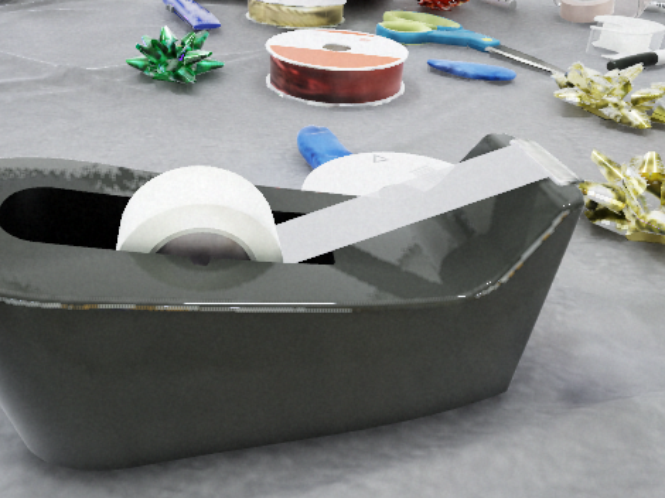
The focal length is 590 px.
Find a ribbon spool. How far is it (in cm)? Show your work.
Position in the image: (338, 62)
Edge pixels: (270, 68), (402, 68)
Size in the image = 402 − 270 = 132 px
True size ≈ 8.9 cm
Distance from the camera = focal length × true size ÷ size in the image = 590 × 8.9 ÷ 132 = 39.8 cm
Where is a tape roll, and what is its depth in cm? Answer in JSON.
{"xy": [589, 9], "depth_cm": 61.9}
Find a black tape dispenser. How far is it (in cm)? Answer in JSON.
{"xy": [85, 384], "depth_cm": 12.8}
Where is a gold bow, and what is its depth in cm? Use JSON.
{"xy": [604, 103], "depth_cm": 36.3}
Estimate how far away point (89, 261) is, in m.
0.13
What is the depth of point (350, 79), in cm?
37.5
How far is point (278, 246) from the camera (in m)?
0.14
